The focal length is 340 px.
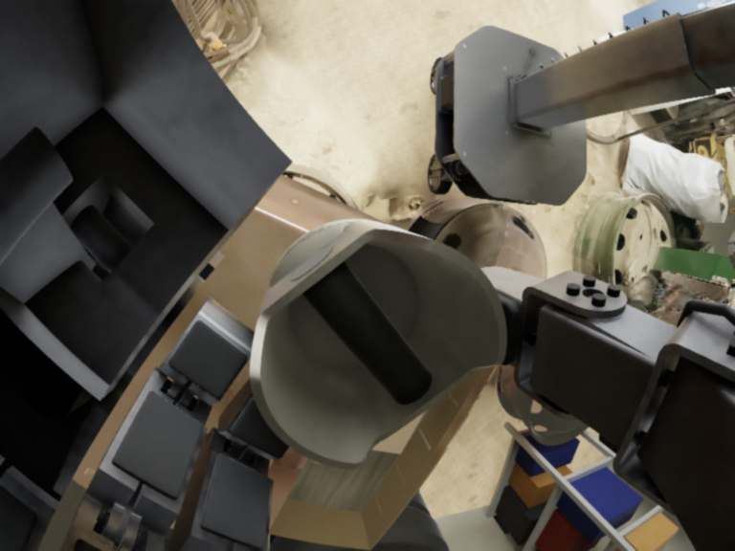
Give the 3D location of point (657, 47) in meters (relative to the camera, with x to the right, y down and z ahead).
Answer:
(0.575, -0.453, 0.388)

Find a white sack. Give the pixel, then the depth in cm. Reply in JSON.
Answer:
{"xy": [699, 193], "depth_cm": 107.6}

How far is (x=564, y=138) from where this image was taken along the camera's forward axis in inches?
38.82

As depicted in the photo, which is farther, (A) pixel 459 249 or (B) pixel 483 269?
(A) pixel 459 249

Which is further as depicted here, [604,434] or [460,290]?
[460,290]

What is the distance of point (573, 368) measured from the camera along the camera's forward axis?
0.073 meters

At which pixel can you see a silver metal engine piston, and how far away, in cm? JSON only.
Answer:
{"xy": [422, 333], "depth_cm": 13.1}

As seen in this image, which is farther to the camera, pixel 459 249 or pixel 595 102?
pixel 459 249

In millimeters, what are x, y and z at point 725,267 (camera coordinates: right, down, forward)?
(1482, -34, 845)

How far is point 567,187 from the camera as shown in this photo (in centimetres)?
102.3

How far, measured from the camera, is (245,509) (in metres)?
0.082

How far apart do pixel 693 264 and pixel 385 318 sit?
1705 millimetres

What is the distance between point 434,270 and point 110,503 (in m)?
0.124

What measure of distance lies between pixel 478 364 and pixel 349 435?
1.82 inches

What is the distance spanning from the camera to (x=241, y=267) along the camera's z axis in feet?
0.655

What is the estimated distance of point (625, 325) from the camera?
64 millimetres

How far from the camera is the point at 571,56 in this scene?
25.09 inches

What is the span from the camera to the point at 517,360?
0.095 meters

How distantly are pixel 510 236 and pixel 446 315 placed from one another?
1100 mm
